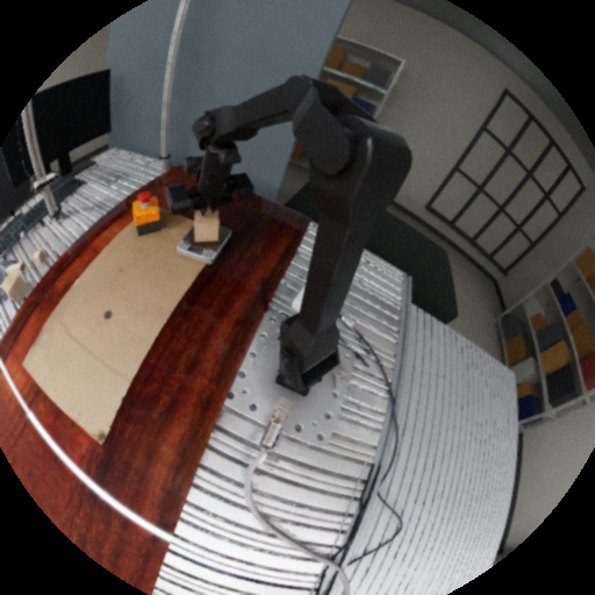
<question>the depth at the digital scale at pixel [208, 256]?
[A] 29.1 centimetres
[B] 50.9 centimetres
[C] 88.9 centimetres</question>
<answer>B</answer>
<question>Depth check: which is nearer the camera, the spot at [167, 425] or the emergency stop button at pixel [150, 215]?
[A] the emergency stop button at pixel [150, 215]
[B] the spot at [167, 425]</question>
<answer>B</answer>
<question>Give me the depth of the cardboard sheet at pixel [134, 276].
[A] 43.8 centimetres
[B] 21.2 centimetres</question>
<answer>A</answer>
<question>How far off is the large wooden block at pixel [208, 231] from whoever took this picture?
[A] 50.3 centimetres
[B] 99.6 centimetres</question>
<answer>A</answer>
<question>Compute the depth of the spot at [163, 162] in camera coordinates.
[A] 231.0 centimetres
[B] 152.8 centimetres
[C] 101.0 centimetres
[D] 66.8 centimetres</question>
<answer>D</answer>
<question>Does the gap between the lens and the spot at [471, 360] exceed 50 centimetres?
[A] Yes
[B] No</question>
<answer>A</answer>
